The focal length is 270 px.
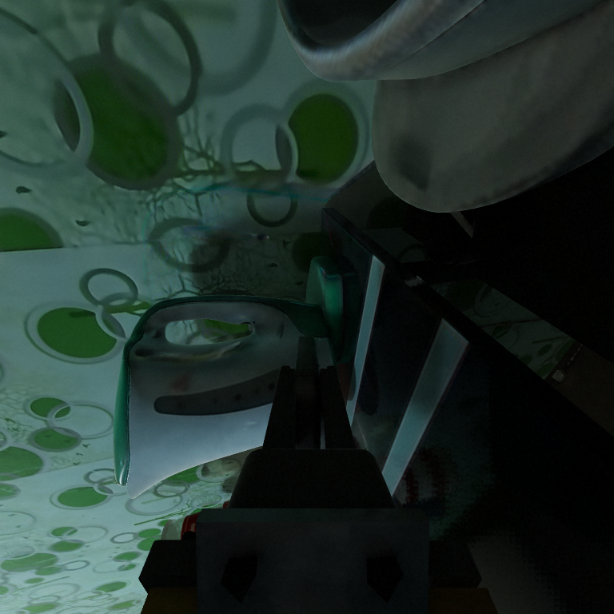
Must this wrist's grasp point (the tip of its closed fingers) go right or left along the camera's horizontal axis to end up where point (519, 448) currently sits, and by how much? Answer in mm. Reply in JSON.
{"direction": "right", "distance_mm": 98}

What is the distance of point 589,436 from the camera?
103 millimetres

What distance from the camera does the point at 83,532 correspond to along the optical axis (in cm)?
68.9

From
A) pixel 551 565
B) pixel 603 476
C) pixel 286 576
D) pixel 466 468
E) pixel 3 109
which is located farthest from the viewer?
pixel 3 109

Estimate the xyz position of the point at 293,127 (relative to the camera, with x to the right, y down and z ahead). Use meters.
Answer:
(-0.016, -0.203, 0.304)

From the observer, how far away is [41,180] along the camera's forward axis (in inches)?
10.90

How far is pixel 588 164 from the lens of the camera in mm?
182

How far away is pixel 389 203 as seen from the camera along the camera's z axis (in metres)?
0.38

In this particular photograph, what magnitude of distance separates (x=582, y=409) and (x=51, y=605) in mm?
1785

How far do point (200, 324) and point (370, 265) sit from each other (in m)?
0.29

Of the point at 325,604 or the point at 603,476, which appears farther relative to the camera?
the point at 603,476

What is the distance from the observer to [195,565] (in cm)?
5.7

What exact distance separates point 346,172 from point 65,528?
100.6cm

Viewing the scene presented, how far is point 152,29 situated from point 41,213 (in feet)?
0.71

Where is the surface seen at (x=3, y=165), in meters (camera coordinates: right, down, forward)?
(-0.297, -0.139, 0.263)

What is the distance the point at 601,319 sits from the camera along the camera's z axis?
186 mm

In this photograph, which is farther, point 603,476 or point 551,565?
point 551,565

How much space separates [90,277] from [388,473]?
16.34 inches

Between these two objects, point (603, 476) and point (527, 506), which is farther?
point (527, 506)

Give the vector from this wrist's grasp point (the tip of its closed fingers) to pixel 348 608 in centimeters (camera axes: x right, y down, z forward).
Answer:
(0.4, -0.3, -9.9)

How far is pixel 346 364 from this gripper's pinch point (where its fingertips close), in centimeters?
22.0

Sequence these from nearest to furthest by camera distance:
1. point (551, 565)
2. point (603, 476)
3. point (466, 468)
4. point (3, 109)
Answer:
point (603, 476) < point (551, 565) < point (466, 468) < point (3, 109)

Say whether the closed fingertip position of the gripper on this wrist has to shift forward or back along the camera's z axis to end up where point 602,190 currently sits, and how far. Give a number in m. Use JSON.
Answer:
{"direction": "forward", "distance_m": 0.046}

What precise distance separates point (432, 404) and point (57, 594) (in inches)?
55.46

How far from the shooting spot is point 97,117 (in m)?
0.26

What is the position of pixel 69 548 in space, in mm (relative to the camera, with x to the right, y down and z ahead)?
(-634, 645, 718)

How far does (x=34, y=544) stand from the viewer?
66.3cm
